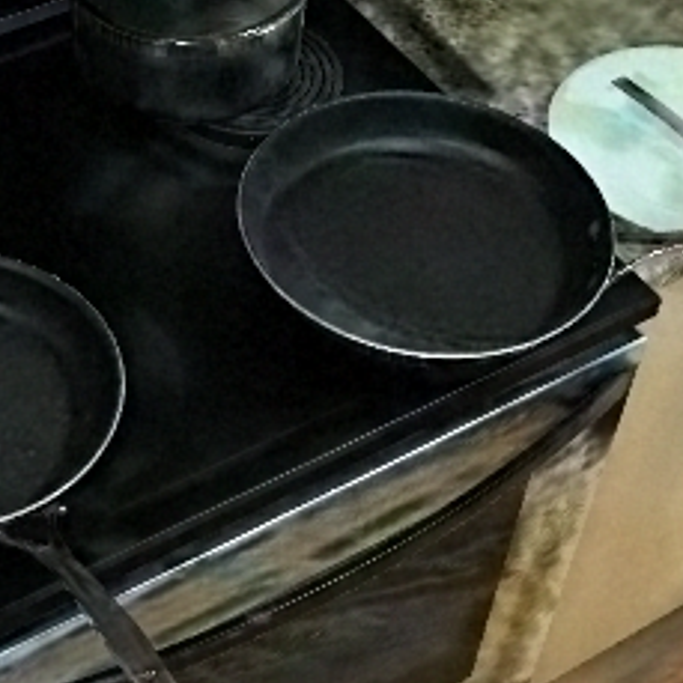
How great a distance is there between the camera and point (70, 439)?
1.371 m

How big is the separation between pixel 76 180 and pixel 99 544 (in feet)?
1.320

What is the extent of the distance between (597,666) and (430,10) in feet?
3.290

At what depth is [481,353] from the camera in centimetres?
141.9

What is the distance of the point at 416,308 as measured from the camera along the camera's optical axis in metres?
1.503

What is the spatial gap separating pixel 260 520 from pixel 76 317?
8.40 inches

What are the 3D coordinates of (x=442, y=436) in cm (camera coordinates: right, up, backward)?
(8.3, -7.8, -149.1)

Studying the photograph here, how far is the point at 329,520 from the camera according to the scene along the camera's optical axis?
1463 millimetres

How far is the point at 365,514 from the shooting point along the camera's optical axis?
149.4 cm

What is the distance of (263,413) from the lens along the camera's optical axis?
4.712 ft

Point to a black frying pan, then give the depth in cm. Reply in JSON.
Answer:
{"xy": [398, 201], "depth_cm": 158.8}

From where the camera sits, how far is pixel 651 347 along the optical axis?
1.833 m

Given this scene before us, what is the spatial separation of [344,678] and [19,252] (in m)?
0.501

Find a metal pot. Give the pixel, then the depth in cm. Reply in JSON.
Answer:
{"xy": [225, 79], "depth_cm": 159.9}

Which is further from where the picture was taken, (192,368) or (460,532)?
(460,532)

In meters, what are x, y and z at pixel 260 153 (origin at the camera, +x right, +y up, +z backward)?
(-0.068, 0.157, -1.550)

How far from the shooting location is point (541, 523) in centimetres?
172.2

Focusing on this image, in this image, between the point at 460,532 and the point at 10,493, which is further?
the point at 460,532
